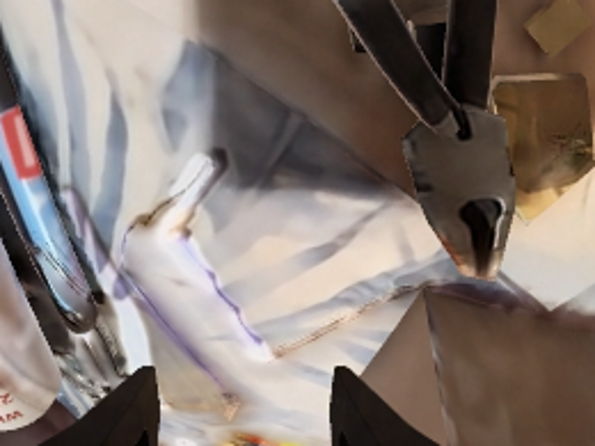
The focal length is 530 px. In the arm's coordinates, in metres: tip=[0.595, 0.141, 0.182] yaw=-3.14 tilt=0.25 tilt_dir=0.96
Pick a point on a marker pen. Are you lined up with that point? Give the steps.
Marker pen: at (60, 271)
Going straight down, the gripper lands at: (285, 175)
Offset right in the image ~ -0.089 m
Offset up in the image ~ -0.042 m
Image right, in the arm's axes = (cos(yaw), sin(yaw)) = (cos(-3.14), sin(-3.14)) = (-1.000, -0.002)
Image up, in the arm's axes = (-sin(yaw), cos(yaw)) = (0.002, -1.000)
Move = offset right * image right + offset up * image up = -0.089 * (-1.000, -0.002) + (-0.042) * (0.002, -1.000) = (0.089, 0.042) m
Target = tip + move = (0.595, 0.141) + (0.089, 0.042) = (0.684, 0.183) m
Length of the move = sqrt(0.089**2 + 0.042**2) = 0.098 m
Lined up (within 0.02 m)? 0.098 >= 0.02, so no
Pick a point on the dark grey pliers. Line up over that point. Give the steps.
Dark grey pliers: at (467, 200)
Going straight down, the gripper lands at: (285, 175)
Offset right in the image ~ 0.056 m
Offset up in the image ~ 0.018 m, after correcting for the viewing angle (in raw pixels, the point is below the landing spot)
Image right, in the arm's axes = (cos(yaw), sin(yaw)) = (cos(-3.14), sin(-3.14)) = (-1.000, -0.002)
Image up, in the arm's axes = (-sin(yaw), cos(yaw)) = (0.002, -1.000)
Move = offset right * image right + offset up * image up = 0.056 * (-1.000, -0.002) + 0.018 * (0.002, -1.000) = (-0.056, -0.018) m
Target = tip + move = (0.595, 0.141) + (-0.056, -0.018) = (0.539, 0.123) m
Length of the move = sqrt((-0.056)**2 + (-0.018)**2) = 0.059 m
Lined up before moving (within 0.02 m)? 0.059 >= 0.02, so no
